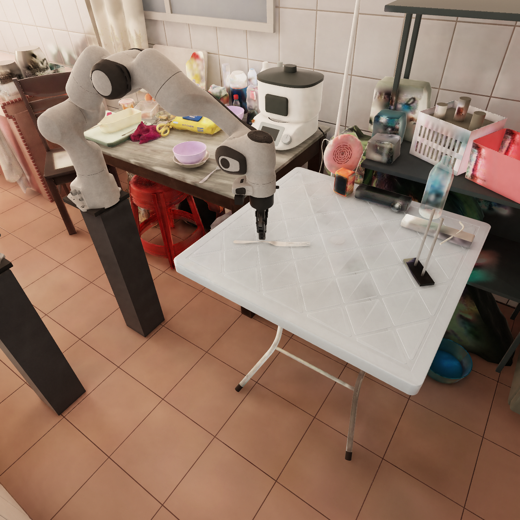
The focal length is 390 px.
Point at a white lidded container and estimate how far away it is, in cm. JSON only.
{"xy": [292, 90], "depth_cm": 172.2}
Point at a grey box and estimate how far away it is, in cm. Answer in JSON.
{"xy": [388, 145], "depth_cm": 149.8}
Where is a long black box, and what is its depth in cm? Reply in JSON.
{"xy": [371, 196], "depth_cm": 148.2}
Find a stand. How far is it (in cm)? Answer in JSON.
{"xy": [423, 276], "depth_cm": 117.2}
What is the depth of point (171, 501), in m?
1.427
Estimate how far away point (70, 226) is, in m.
2.640
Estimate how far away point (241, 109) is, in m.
2.114
